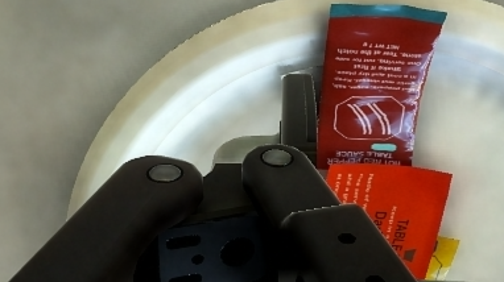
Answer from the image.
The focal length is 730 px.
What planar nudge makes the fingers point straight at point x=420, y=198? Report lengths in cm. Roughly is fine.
Right by 2 cm, down by 8 cm
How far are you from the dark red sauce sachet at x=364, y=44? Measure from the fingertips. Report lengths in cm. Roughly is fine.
6 cm
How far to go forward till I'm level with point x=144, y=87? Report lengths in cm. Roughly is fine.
7 cm
